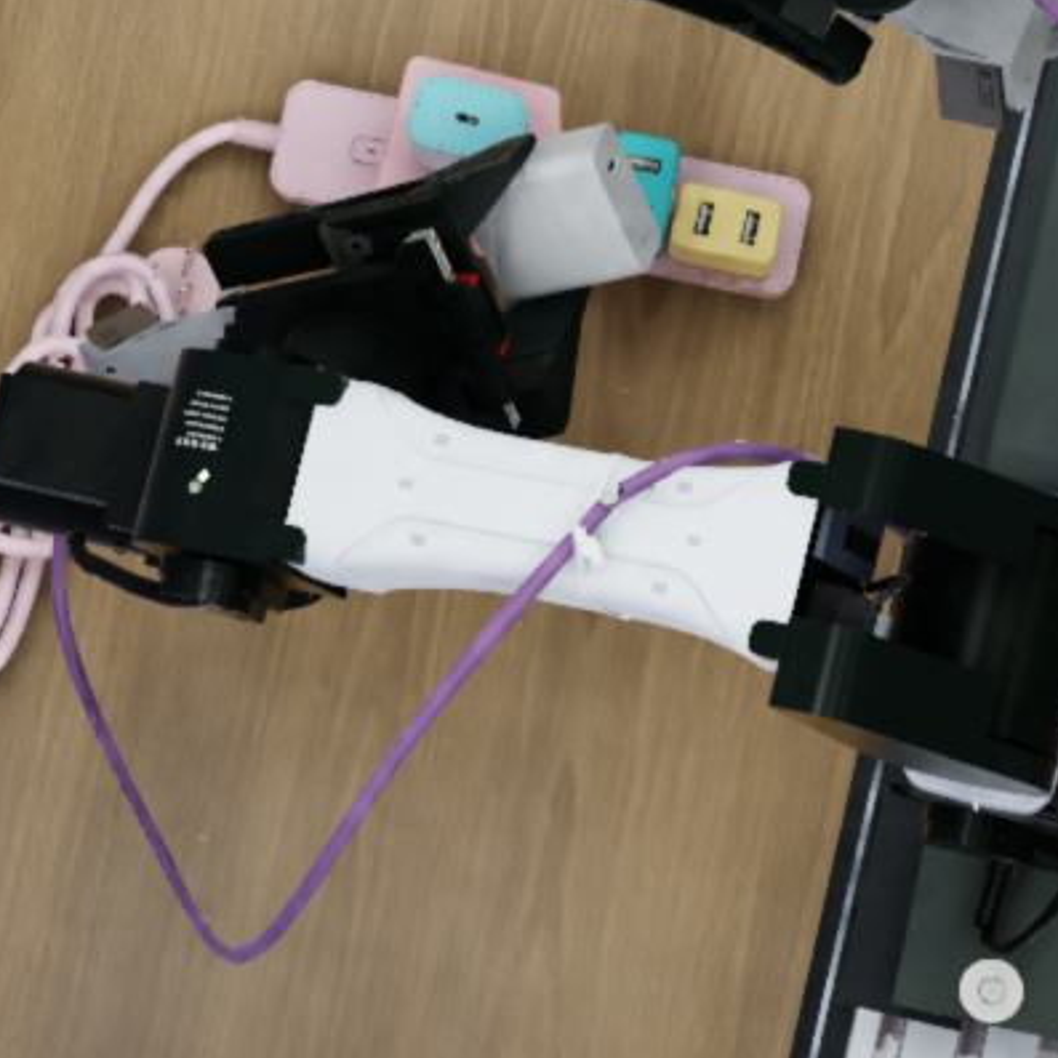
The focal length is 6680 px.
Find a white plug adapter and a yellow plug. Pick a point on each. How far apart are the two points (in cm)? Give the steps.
White plug adapter: at (552, 241), depth: about 237.7 cm
Yellow plug: at (710, 222), depth: about 250.6 cm
Offset in the image plane: about 6.2 cm
Depth offset = 250.6 - 237.7 = 12.9 cm
Distance = sqrt(offset in the image plane^2 + depth offset^2) = sqrt(6.2^2 + 12.9^2) = 14.3 cm
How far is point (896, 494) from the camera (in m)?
2.07
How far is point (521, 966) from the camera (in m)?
2.52
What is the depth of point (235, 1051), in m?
2.52
